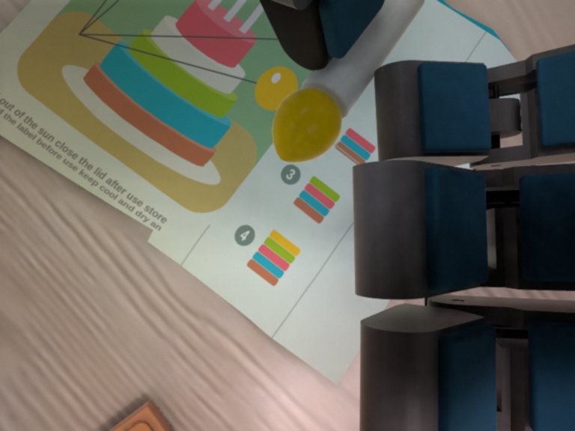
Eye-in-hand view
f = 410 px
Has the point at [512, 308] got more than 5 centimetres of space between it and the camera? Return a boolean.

True

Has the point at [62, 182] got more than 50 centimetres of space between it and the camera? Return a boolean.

False

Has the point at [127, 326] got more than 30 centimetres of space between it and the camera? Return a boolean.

False

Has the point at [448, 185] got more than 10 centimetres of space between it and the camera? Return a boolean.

False

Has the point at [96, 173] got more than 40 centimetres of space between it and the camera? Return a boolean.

False

